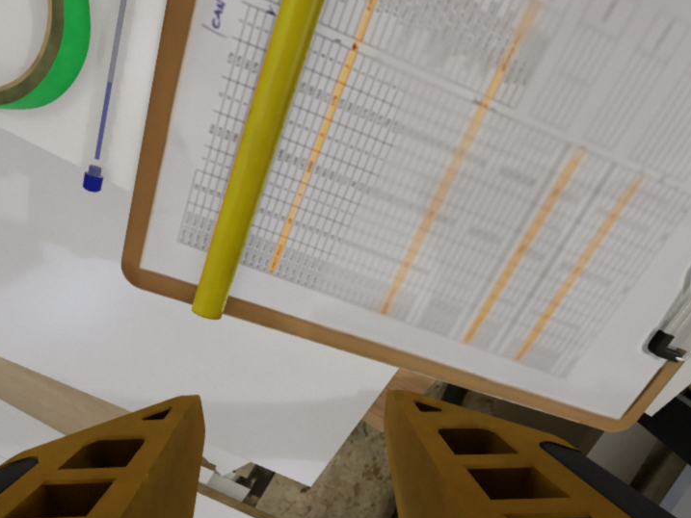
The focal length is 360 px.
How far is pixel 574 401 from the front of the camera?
0.234 metres

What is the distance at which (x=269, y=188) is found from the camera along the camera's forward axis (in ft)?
0.578

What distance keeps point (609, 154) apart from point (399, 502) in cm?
18.6

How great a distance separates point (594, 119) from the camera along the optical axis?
18.3cm

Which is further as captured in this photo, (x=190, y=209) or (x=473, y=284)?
(x=473, y=284)

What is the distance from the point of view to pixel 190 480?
0.245ft

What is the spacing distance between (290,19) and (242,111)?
4.2 cm

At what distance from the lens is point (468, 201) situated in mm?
189

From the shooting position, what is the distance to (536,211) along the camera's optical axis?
194 millimetres

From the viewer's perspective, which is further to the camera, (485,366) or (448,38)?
(485,366)

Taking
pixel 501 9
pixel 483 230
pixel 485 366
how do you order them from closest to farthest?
1. pixel 501 9
2. pixel 483 230
3. pixel 485 366

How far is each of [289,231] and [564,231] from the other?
14.0cm

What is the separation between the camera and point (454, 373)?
221mm

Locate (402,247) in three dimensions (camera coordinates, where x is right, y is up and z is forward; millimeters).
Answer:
(28, 6, 193)

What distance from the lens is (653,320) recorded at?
22.0 centimetres

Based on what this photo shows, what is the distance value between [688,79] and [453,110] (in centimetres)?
10.3

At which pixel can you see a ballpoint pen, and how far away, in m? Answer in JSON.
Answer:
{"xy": [123, 11], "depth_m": 0.144}

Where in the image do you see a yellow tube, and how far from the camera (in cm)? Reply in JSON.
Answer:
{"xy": [293, 41], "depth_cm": 15.4}

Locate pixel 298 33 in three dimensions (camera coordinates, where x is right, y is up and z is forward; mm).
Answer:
(-21, 96, 153)
